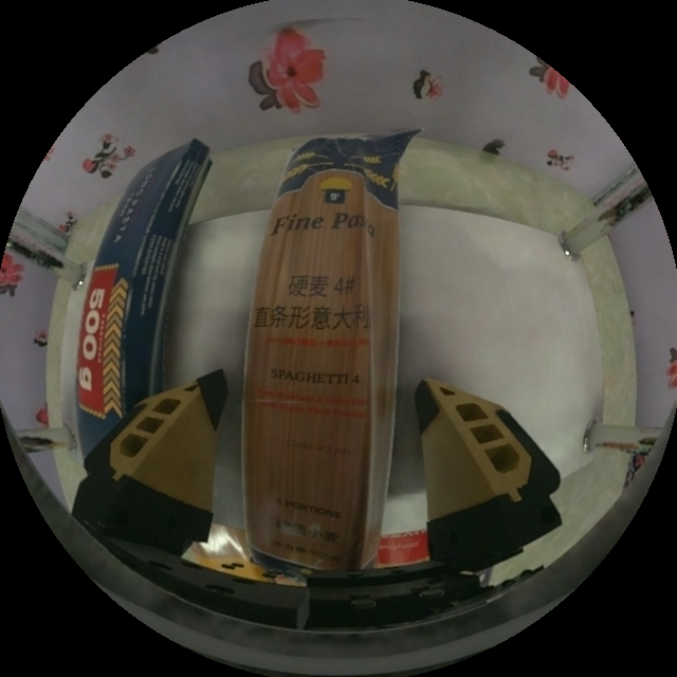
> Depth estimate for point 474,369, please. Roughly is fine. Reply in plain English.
Along the camera's viewing axis, point 474,369 is 4 in out.
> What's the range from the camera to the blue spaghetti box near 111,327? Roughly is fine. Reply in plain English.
The z-distance from the camera to the blue spaghetti box near 111,327 is 3 in.
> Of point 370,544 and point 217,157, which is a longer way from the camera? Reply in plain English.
Measured from the camera, the farther of point 370,544 and point 217,157 is point 217,157.
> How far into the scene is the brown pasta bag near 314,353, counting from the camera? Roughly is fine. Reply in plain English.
Measured from the camera, the brown pasta bag near 314,353 is 4 in away.
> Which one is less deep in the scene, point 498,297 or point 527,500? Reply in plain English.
Between point 498,297 and point 527,500, the one that comes first in depth is point 527,500.
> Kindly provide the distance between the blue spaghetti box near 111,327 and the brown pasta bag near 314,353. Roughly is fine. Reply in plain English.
The estimated distance from the brown pasta bag near 314,353 to the blue spaghetti box near 111,327 is 4 in.
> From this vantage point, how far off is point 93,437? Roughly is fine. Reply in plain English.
The scene depth at point 93,437 is 3 in.
